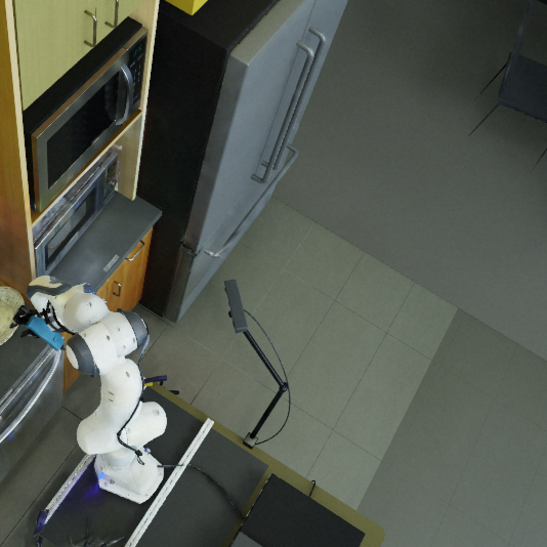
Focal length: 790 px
- Quick one: depth of point (401, 363)?
A: 2.45 m
B: 3.90 m
- B: 3.90 m
- how far apart the dishwasher door at (16, 431) and point (238, 426)
A: 0.51 m
B: 1.04 m
- B: 1.04 m
- Tell which is farther away: the dishwasher door at (16, 431) or point (238, 426).
A: point (238, 426)
B: the dishwasher door at (16, 431)
- A: point (238, 426)
- Work out how far point (12, 467) is from the camera's viewpoint.
A: 3.25 m
B: 2.05 m
- A: 3.25 m
